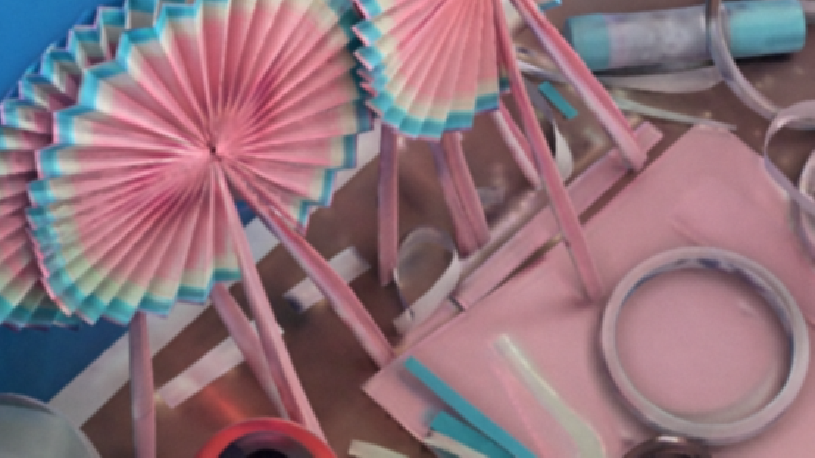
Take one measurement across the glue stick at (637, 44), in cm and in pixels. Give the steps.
Real span ≈ 2.4 cm
Opposite edges: (634, 13), (639, 64)
Span in the image = √((639 − 634)² + (64 − 13)²) = 51 px
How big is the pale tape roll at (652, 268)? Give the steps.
Real span ≈ 8.9 cm
Opposite edges: (602, 320), (807, 369)
Span in the image = √((807 − 602)² + (369 − 320)²) = 211 px
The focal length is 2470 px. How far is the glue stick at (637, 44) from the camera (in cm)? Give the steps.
Distance = focal length × real span ÷ span in the image = 2470 × 2.4 ÷ 51 = 116.2 cm
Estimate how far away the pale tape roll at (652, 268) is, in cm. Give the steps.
Distance = focal length × real span ÷ span in the image = 2470 × 8.9 ÷ 211 = 104.2 cm
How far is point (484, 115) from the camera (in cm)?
112.9
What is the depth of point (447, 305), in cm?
108.1
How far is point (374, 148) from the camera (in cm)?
112.0
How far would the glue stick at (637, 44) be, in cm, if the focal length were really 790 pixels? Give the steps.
Distance = focal length × real span ÷ span in the image = 790 × 2.4 ÷ 51 = 37.2 cm
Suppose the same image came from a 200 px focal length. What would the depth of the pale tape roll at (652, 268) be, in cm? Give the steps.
Distance = focal length × real span ÷ span in the image = 200 × 8.9 ÷ 211 = 8.4 cm
